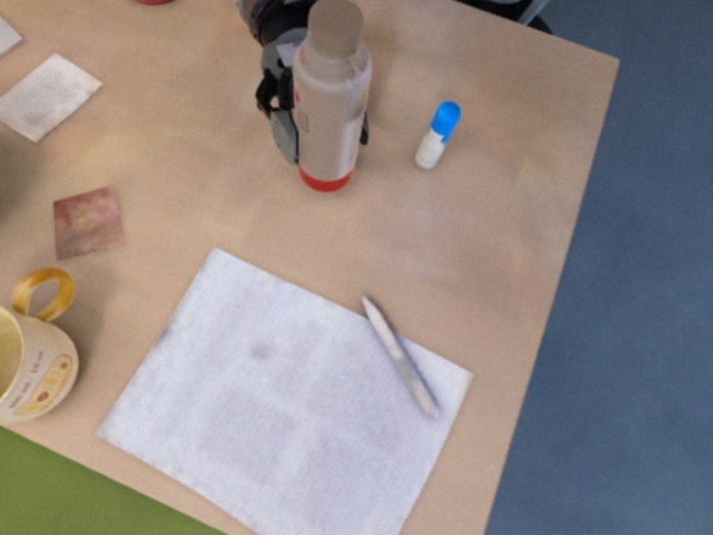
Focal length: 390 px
Which one is less deep in the scene, the point at (x=601, y=533) or the white paper slip @ (x=55, y=89)?
A) the white paper slip @ (x=55, y=89) B) the point at (x=601, y=533)
A) the white paper slip @ (x=55, y=89)
Which one is less deep in the scene, the white bottle @ (x=345, y=71) or the white pen @ (x=371, y=313)?
A) the white pen B) the white bottle
B) the white bottle
Which one is less deep in the scene, the point at (x=282, y=435) or the cream mug @ (x=33, y=364)?
A) the cream mug @ (x=33, y=364) B) the point at (x=282, y=435)
A) the cream mug @ (x=33, y=364)
Which one is less deep in the scene, the point at (x=111, y=397) or the point at (x=305, y=187)?
A) the point at (x=111, y=397) B) the point at (x=305, y=187)
A) the point at (x=111, y=397)
The pinkish square card @ (x=76, y=221) is less than 20 centimeters from camera, true?
A) Yes B) No
B) No
depth of the point at (x=462, y=187)
A) 19.8 centimeters B) 47.3 centimeters C) 30.6 centimeters D) 73.1 centimeters
B) 47.3 centimeters
Does the white rectangular sheet @ (x=241, y=346) lie beyond 60 centimeters of the camera?
A) Yes B) No
B) No
How far off is the point at (x=240, y=71) from whoever took this picture?
A) 176.7 centimeters B) 49.5 centimeters C) 75.7 centimeters D) 115.6 centimeters
B) 49.5 centimeters
